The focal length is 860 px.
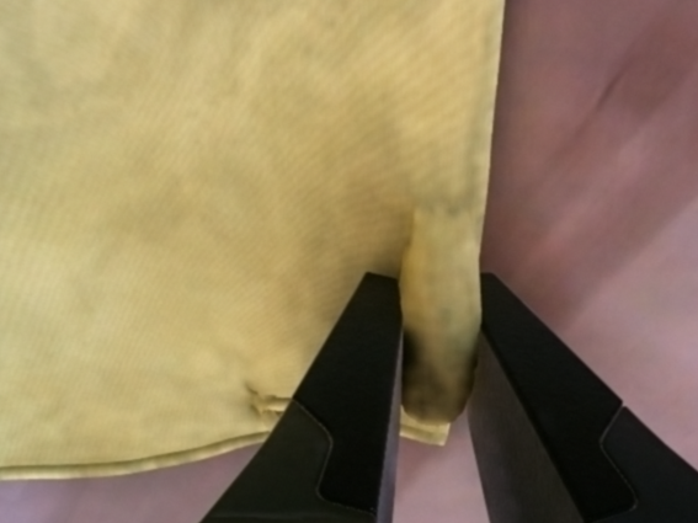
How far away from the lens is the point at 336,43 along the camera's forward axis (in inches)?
3.91

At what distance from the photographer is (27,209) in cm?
11.8

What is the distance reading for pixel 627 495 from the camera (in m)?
0.077

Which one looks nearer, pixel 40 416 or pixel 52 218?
pixel 52 218

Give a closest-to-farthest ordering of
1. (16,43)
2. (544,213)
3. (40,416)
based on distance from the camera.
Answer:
(16,43) → (544,213) → (40,416)

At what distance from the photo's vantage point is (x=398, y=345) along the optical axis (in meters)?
0.101

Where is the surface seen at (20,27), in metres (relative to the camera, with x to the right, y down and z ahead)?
(-0.038, -0.027, 0.100)

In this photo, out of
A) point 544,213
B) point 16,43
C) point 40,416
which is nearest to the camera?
point 16,43

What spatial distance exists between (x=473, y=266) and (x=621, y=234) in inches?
1.28

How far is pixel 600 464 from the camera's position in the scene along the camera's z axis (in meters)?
0.081

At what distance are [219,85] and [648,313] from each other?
0.075 meters

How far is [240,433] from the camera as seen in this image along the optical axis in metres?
0.146

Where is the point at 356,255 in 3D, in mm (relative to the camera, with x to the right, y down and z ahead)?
(1, -1, 118)

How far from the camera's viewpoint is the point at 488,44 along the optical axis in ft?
0.318

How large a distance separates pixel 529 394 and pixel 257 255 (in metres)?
0.047

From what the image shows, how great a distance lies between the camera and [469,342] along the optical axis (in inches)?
4.10

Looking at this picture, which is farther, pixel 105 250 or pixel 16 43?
pixel 105 250

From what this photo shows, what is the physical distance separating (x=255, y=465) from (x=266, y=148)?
0.045 metres

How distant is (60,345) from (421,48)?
7.5 cm

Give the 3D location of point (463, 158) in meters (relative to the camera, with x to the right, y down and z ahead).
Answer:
(0.014, -0.013, 0.104)

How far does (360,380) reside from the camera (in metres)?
0.094

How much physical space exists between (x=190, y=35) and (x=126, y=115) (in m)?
0.015

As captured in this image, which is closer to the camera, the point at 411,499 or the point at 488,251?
the point at 488,251
